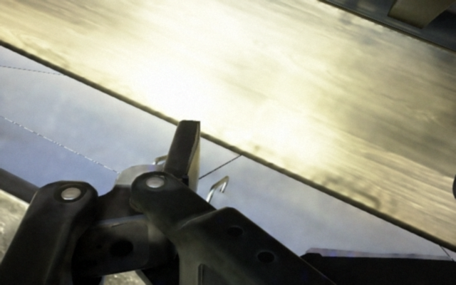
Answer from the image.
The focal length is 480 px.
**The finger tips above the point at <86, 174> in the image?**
yes

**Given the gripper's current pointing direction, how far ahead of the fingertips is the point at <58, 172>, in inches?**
10.7 inches

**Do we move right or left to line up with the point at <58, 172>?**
left

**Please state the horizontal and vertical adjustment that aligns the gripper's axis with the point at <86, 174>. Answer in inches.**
left 8.0 inches, down 7.8 inches

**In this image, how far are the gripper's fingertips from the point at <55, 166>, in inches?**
16.2 inches

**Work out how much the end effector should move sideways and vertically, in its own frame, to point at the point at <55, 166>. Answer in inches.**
left 9.1 inches, down 7.2 inches

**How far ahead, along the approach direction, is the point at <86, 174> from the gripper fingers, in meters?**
0.297 meters

